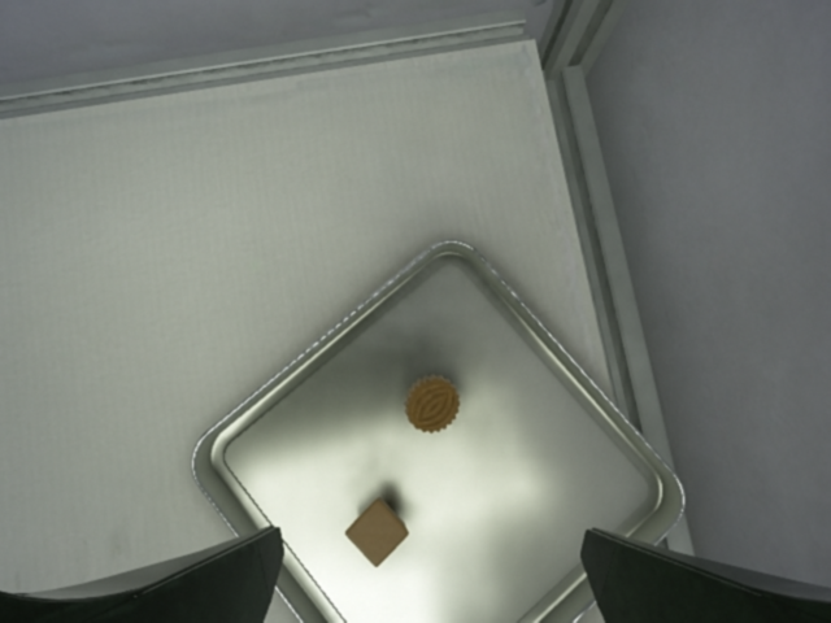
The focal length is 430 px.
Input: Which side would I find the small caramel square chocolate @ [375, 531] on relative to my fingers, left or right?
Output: left
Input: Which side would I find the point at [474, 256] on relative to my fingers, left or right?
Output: right
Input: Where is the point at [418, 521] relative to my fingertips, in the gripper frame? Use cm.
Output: left by 0.2, down by 8.2, forward by 7.0
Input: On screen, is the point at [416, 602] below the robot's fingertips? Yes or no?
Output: Yes
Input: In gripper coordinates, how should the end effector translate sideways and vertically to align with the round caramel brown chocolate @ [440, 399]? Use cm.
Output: right by 0.8, down by 1.7
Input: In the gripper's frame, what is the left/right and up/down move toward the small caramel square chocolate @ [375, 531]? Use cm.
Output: left by 2.2, down by 7.2
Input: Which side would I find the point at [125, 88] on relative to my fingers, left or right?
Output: left
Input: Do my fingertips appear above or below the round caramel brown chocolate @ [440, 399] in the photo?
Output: Below
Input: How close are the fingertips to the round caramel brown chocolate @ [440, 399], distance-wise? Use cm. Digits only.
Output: 8.4
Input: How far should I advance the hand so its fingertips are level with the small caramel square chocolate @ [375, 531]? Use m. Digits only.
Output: 0.055
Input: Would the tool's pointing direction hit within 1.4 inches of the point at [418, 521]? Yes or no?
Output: No
